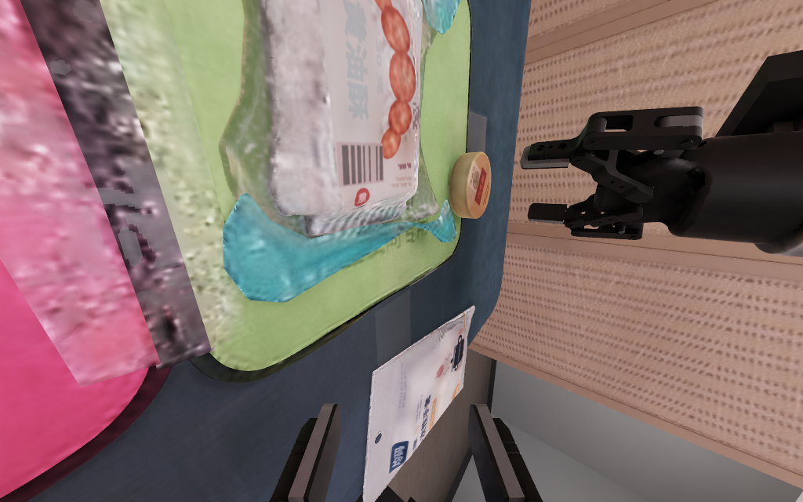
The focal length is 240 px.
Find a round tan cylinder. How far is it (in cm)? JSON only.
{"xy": [477, 168], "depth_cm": 27.4}
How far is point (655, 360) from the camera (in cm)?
62.9
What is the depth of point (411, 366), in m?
0.273
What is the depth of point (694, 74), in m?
0.516
